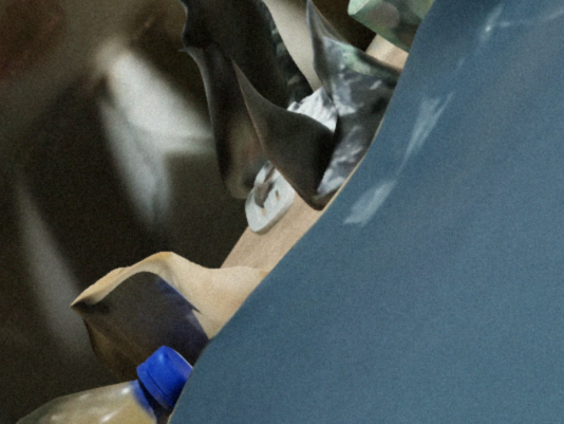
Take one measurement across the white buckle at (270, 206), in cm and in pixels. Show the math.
Real size ≈ 2.4 cm
Edges: (253, 189), (281, 217)
Size in the image = √((281 − 253)² + (217 − 189)²) = 40 px
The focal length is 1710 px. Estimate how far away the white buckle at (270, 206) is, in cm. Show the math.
Depth = focal length × real size / size in the image = 1710 × 2.4 / 40 = 102.6 cm
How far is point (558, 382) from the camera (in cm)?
61.7
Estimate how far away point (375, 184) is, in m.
0.901
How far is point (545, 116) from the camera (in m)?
0.789
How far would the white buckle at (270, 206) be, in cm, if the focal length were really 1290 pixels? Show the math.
Depth = focal length × real size / size in the image = 1290 × 2.4 / 40 = 77.4 cm
